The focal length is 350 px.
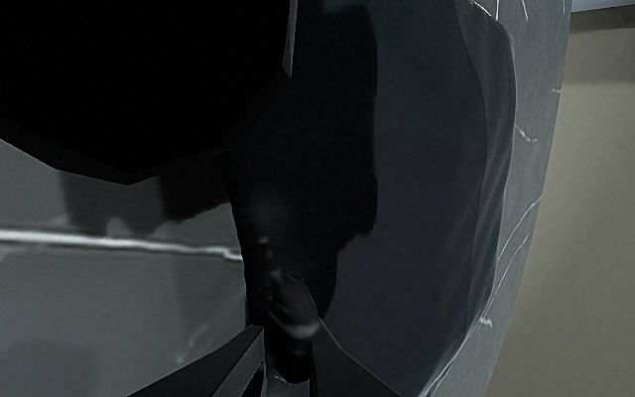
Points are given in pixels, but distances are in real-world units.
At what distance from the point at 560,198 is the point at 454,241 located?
3.932 feet

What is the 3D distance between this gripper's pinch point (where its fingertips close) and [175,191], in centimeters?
7.5

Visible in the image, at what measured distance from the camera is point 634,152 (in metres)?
1.038

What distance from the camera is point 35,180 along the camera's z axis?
112 mm

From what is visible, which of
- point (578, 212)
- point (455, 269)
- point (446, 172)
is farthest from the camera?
point (578, 212)

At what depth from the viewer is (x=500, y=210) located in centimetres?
23.2

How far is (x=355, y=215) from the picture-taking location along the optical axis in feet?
0.404

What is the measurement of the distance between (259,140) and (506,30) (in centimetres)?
23.0

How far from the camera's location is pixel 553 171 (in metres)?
1.159

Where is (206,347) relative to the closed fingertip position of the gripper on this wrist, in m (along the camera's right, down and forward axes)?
(-0.045, 0.027, 0.053)

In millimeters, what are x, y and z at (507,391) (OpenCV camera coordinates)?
(608, 617, 1127)

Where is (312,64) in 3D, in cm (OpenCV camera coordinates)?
(-0.2, -4.1, 10.9)

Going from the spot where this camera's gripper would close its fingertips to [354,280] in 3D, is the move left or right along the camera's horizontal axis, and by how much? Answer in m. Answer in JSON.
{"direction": "right", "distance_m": 0.023}

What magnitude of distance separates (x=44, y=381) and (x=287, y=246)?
0.342ft

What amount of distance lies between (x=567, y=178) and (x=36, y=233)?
135.5 cm

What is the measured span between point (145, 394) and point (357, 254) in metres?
0.082

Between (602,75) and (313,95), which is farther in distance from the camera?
(602,75)

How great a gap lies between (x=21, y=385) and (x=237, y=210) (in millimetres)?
101

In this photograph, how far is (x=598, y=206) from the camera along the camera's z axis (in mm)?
1067

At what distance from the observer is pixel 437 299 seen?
16.9 centimetres

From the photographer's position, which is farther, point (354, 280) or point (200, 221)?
point (200, 221)

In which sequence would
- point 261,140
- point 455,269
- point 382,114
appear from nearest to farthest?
point 261,140 → point 382,114 → point 455,269

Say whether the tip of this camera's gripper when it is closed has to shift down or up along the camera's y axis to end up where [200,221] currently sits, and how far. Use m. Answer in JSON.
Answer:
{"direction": "up", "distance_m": 0.036}

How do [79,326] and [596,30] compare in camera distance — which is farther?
[596,30]

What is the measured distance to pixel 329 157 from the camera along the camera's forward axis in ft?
0.376

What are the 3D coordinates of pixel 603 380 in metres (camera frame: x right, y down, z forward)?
(0.803, 0.511, 0.989)

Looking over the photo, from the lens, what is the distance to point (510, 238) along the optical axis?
59.0cm
